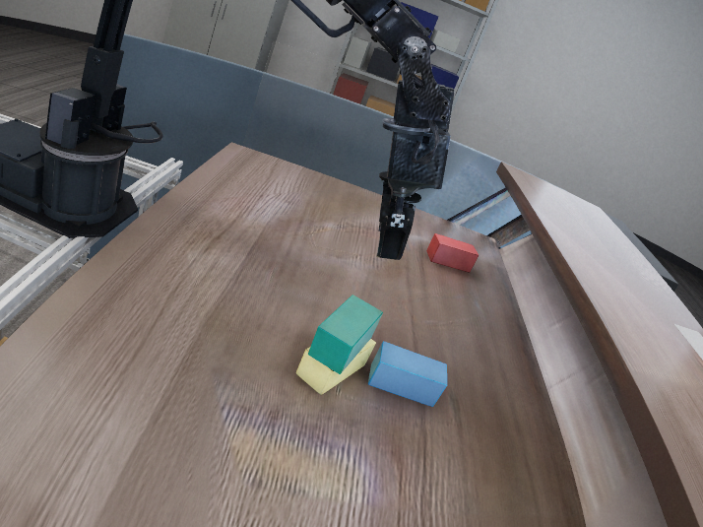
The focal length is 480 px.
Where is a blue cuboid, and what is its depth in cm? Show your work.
Location: (422, 387)
Endpoints: (372, 361), (445, 387)
Size in the image = √((445 − 372)² + (387 − 361)²) = 77 px
Real size ≈ 6.6 cm
Depth = focal length × real size / size in the image = 480 × 6.6 / 77 = 41.1 cm
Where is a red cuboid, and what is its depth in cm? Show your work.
Location: (440, 249)
Endpoints: (429, 246), (476, 260)
Size in the image = √((476 − 429)² + (260 − 246)²) = 49 px
Real size ≈ 6.7 cm
Depth = focal length × real size / size in the image = 480 × 6.7 / 49 = 65.6 cm
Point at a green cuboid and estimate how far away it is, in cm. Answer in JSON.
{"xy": [334, 351], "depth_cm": 33.8}
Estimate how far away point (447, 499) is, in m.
0.31
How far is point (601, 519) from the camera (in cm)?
31.5
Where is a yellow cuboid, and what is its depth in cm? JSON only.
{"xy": [305, 371], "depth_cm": 36.2}
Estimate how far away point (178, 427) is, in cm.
28.9
